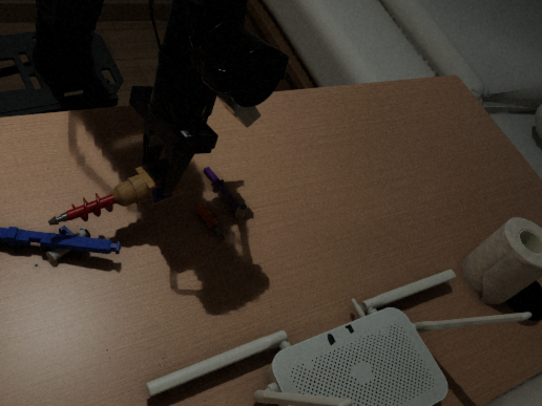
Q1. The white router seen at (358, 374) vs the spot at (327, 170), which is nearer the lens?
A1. The white router seen at (358, 374)

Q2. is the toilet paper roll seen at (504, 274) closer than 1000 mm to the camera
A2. Yes

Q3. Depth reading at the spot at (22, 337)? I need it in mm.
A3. ~487 mm

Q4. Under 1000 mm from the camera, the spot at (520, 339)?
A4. Yes

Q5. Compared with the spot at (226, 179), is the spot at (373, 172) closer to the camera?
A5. No

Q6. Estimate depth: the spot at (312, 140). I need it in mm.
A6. ~801 mm

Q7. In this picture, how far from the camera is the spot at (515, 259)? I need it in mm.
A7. ~658 mm

